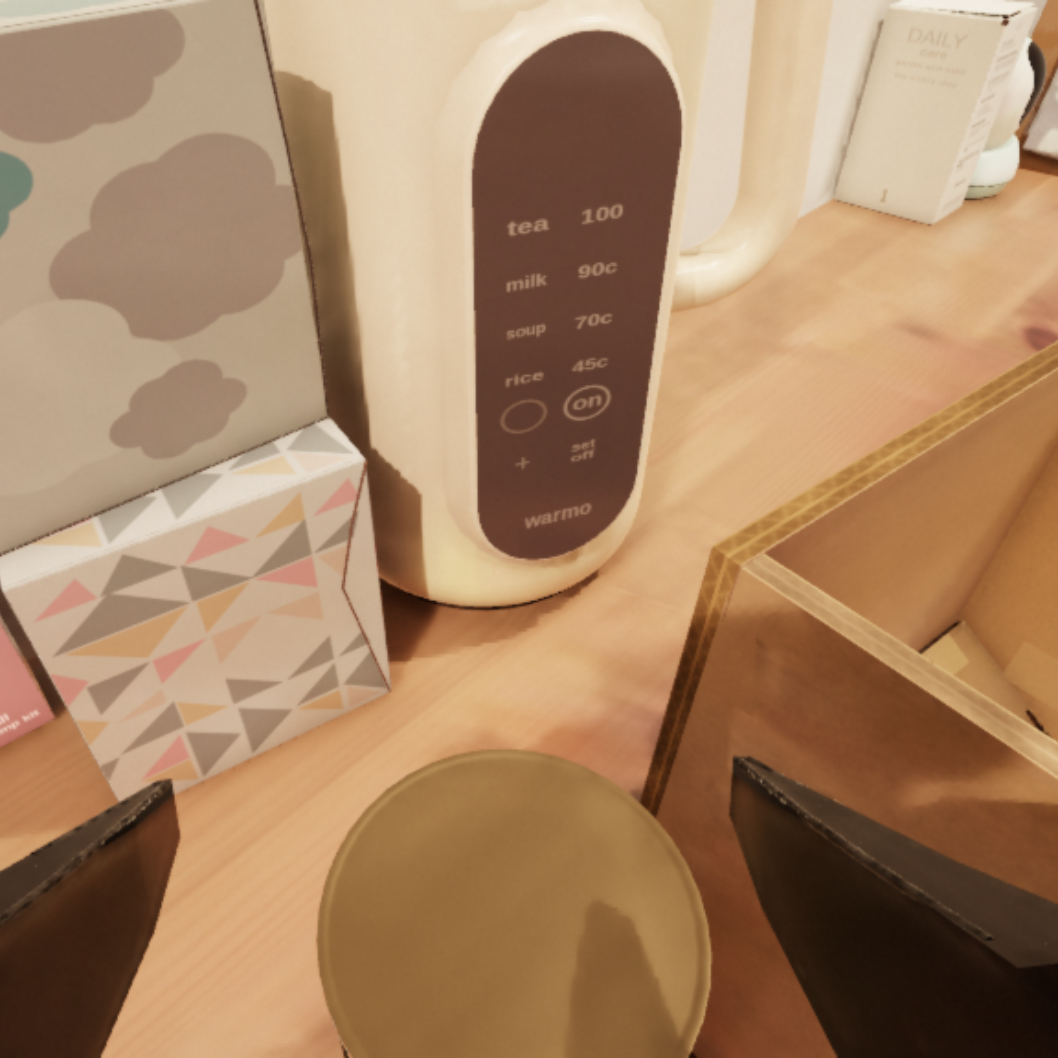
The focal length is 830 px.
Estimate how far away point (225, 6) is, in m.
0.194
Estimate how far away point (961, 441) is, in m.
0.177
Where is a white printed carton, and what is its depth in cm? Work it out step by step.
Pixel: (930, 67)
Endpoints: (867, 82), (995, 119)
Apparent size = sqrt((995 - 867)**2 + (119 - 82)**2) = 133 px
True size ~ 10.0 cm
Distance from the camera = focal length * true size / apparent size = 830 * 10.0 / 133 = 62.4 cm
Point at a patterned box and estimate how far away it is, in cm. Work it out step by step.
Pixel: (278, 581)
Endpoints: (55, 687), (376, 552)
Apparent size = sqrt((376 - 55)**2 + (687 - 552)**2) = 348 px
True size ~ 10.9 cm
Distance from the camera = focal length * true size / apparent size = 830 * 10.9 / 348 = 26.0 cm
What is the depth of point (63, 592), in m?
0.234
